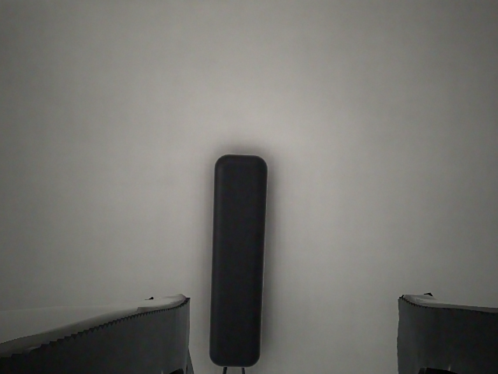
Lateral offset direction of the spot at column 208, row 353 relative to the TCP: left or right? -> left
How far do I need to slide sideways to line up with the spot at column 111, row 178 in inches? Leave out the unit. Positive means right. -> -1.6
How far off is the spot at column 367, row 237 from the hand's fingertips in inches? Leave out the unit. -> 2.5
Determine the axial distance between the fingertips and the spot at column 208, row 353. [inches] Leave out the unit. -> 2.2
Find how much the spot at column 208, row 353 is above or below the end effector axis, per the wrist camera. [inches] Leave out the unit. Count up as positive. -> -1.3
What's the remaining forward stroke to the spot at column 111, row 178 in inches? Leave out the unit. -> 2.3
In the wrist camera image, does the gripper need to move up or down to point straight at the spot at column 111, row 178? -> up
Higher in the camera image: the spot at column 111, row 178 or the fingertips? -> the spot at column 111, row 178
